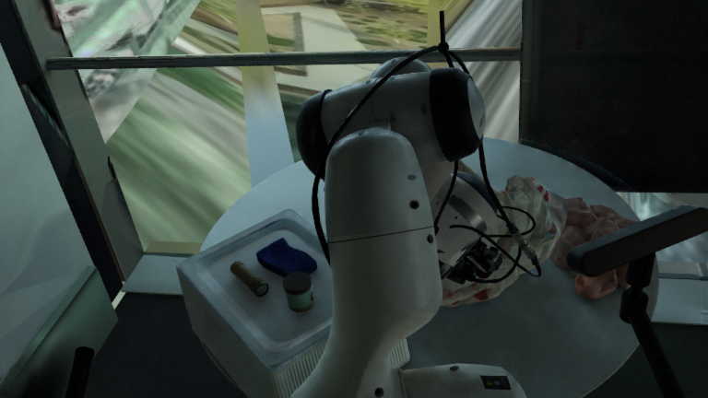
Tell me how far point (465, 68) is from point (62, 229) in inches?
72.91

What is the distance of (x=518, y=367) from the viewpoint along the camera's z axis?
1242 mm

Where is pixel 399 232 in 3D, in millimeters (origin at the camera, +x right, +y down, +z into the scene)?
(43, 32, 664)

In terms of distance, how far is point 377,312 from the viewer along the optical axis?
0.66 m

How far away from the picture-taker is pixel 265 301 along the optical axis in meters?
1.22

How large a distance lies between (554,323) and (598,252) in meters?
0.60

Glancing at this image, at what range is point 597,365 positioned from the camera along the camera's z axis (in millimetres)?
1227

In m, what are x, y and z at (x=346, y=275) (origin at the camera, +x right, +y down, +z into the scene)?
(-0.008, 0.075, 0.677)

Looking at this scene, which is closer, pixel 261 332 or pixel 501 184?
pixel 261 332

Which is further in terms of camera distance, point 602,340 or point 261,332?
point 602,340

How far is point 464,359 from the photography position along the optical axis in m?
1.27

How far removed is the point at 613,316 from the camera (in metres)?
1.32

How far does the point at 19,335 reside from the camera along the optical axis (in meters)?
2.09

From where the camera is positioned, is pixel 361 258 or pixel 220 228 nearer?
pixel 361 258

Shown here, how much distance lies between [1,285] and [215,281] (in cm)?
105.8

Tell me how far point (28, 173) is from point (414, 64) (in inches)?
64.88

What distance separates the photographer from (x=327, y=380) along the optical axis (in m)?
0.68

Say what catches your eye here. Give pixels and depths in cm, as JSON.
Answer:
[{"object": "bronze torch", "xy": [260, 291], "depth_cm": 123.0}, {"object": "blue sponge", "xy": [276, 260], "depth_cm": 128.4}]
